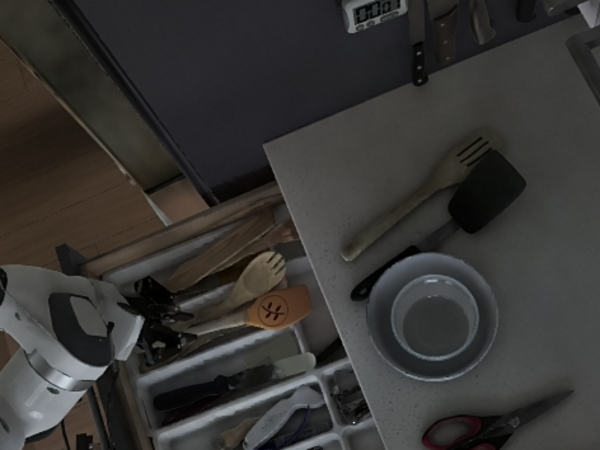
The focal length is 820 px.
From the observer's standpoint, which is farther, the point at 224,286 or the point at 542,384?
the point at 224,286

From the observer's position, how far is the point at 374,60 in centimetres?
120.6

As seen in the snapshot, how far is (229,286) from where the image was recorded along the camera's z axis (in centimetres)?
134.7

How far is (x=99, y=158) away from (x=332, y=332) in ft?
4.229

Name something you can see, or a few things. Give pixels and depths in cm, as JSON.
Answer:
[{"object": "spreader", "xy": [173, 397], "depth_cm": 132.1}, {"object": "black spatula", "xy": [496, 192], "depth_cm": 115.5}]

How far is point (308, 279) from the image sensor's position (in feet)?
4.504

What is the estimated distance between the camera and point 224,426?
1.313 meters

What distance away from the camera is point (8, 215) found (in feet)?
7.853

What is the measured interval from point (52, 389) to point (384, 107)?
639mm

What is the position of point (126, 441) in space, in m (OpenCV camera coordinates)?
(-0.256, 0.321, 1.221)

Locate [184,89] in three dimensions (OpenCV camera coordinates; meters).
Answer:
(-0.151, -0.178, 1.119)

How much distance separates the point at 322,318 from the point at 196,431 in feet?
0.890

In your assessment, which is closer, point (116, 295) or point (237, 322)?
point (116, 295)

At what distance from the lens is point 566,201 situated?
117.9cm

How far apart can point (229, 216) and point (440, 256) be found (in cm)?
40.9

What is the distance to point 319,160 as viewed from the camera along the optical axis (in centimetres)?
127.4

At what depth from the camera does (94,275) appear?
1.388 meters

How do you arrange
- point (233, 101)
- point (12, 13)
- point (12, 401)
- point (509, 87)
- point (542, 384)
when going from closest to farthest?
point (12, 13) < point (12, 401) < point (542, 384) < point (233, 101) < point (509, 87)
